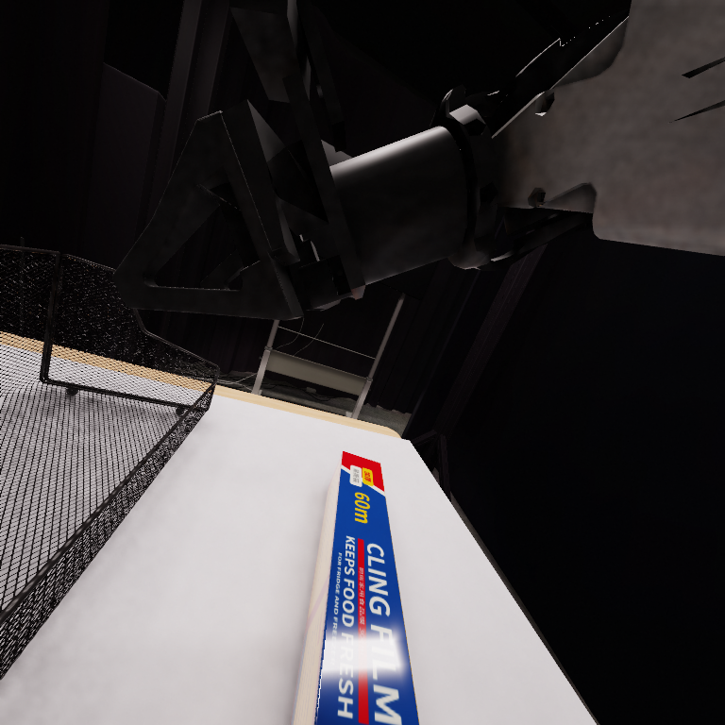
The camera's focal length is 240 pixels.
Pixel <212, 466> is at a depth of 26.6 cm.
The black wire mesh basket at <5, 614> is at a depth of 9.3 cm.
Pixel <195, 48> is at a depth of 104.1 cm.
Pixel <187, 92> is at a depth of 107.2 cm.
